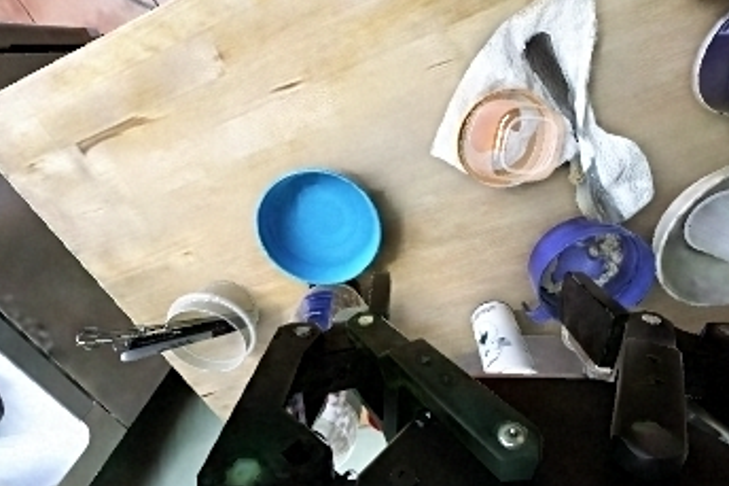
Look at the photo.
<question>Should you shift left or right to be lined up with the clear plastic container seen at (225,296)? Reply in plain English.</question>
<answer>With the gripper as reference, the clear plastic container seen at (225,296) sits to the left.</answer>
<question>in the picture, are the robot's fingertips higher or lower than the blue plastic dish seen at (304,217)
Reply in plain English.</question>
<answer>In the picture, the robot's fingertips appear lower than the blue plastic dish seen at (304,217).</answer>
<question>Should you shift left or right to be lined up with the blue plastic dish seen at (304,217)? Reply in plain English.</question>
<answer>With the gripper as reference, the blue plastic dish seen at (304,217) sits to the left.</answer>
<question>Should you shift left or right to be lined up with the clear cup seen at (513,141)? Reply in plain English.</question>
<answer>With the gripper as reference, the clear cup seen at (513,141) sits to the right.</answer>
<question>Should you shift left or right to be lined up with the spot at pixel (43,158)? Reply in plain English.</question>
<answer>With the gripper as reference, the spot at pixel (43,158) sits to the left.</answer>
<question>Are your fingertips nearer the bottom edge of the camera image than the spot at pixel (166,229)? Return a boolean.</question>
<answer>True.</answer>
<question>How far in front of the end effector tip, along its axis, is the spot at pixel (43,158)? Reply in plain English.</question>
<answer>The gripper's remaining advance to be level with the spot at pixel (43,158) is 22.2cm.</answer>
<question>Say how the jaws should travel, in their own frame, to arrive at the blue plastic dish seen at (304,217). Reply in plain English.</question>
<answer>In the end effector's frame, the offset from the fingertips to the blue plastic dish seen at (304,217) is 12.5cm to the left, 3.3cm down and 22.3cm forward.</answer>
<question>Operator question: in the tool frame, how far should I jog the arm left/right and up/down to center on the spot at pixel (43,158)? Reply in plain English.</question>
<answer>In the gripper's frame, pointing the fingers straight at the spot at pixel (43,158) calls for a shift of 37.4cm to the left and 2.4cm up.</answer>
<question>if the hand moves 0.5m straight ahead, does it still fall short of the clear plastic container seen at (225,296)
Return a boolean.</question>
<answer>false</answer>
